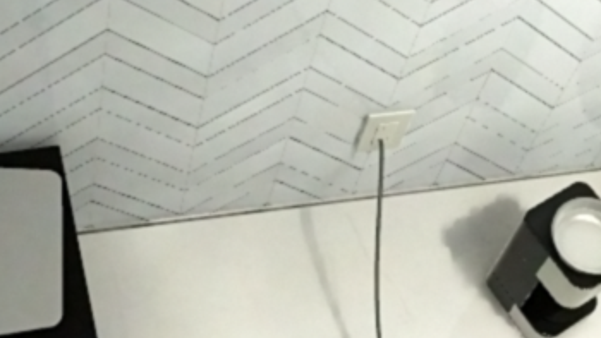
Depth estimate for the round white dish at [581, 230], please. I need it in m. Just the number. 2.5
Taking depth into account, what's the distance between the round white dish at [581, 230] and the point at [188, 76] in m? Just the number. 0.7
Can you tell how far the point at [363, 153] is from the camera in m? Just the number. 2.6
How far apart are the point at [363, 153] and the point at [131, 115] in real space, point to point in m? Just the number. 0.4
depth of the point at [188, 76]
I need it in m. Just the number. 2.2
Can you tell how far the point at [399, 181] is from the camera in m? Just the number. 2.7
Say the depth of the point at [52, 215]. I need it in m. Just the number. 2.2
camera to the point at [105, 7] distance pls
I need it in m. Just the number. 2.0
